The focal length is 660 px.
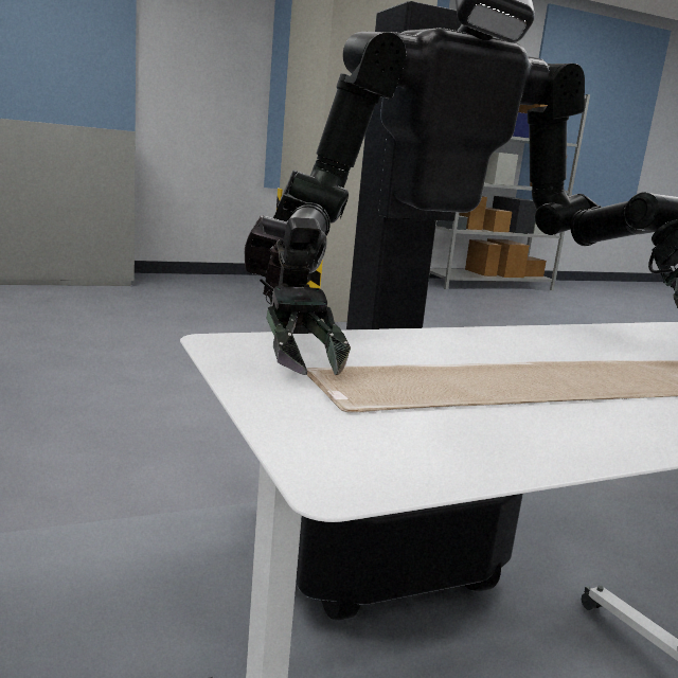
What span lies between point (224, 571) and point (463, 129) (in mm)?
1251

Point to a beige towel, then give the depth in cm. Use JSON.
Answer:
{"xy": [440, 381], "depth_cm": 95.0}

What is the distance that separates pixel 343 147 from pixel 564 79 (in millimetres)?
513

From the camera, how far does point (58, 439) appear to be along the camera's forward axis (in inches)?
93.88

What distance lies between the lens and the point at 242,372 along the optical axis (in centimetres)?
92.6

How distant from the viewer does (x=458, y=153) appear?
141.9 cm

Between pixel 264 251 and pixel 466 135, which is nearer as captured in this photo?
pixel 264 251

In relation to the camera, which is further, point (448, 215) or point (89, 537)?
point (89, 537)

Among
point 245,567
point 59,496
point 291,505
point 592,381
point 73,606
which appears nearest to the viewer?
point 291,505

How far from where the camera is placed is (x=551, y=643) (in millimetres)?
1591

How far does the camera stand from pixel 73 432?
2445mm

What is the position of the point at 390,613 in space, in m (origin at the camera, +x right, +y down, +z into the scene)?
(0.128, 0.687, 1.639)

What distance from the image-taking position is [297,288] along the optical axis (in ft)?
3.271

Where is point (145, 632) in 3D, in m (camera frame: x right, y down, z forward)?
(-0.441, 0.671, 1.499)

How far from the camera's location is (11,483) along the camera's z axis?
2062 mm

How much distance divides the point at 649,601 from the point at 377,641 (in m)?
0.795

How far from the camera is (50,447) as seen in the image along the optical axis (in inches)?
91.18

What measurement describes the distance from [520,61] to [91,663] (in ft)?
5.124
